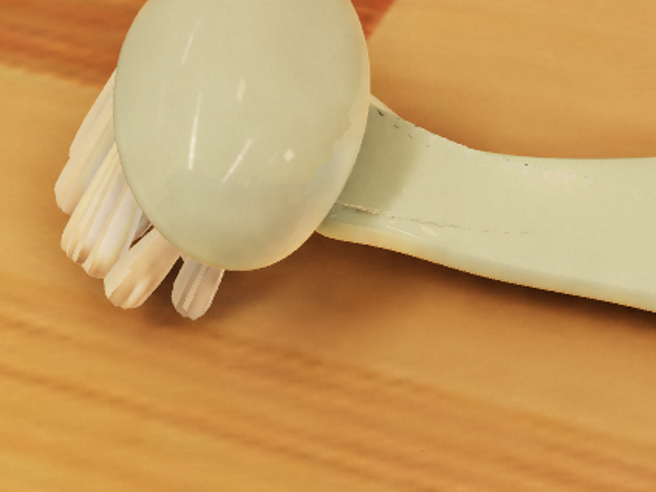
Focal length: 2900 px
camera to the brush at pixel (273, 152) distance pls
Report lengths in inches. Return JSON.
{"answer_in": 10.2}
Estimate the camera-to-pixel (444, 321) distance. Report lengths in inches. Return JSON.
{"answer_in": 11.0}
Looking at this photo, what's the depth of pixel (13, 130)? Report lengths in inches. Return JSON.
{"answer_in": 12.0}
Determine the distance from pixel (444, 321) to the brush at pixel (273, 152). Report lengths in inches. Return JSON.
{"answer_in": 1.2}
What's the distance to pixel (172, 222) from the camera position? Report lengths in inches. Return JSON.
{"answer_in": 10.2}
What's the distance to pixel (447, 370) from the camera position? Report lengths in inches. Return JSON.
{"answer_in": 10.8}
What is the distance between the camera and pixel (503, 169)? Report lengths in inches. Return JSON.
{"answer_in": 11.1}
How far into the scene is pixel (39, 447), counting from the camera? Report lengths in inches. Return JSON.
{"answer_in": 10.5}
